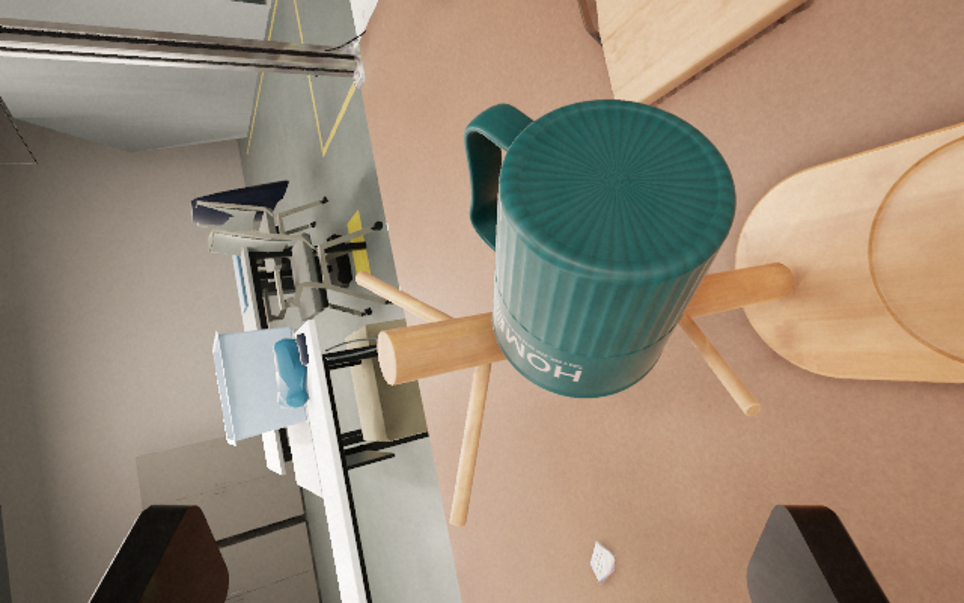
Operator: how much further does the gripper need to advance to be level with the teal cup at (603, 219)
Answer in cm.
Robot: About 9.3 cm, forward only.
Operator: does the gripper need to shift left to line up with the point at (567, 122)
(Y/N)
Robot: N.
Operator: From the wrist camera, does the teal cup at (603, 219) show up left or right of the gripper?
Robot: Should be right.
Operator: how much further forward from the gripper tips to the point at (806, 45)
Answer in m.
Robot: Around 0.319 m to go.
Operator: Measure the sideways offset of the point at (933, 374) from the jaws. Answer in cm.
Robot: From here, 24.7 cm right.
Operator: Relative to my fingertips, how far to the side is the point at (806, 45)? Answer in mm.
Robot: Roughly 205 mm right.
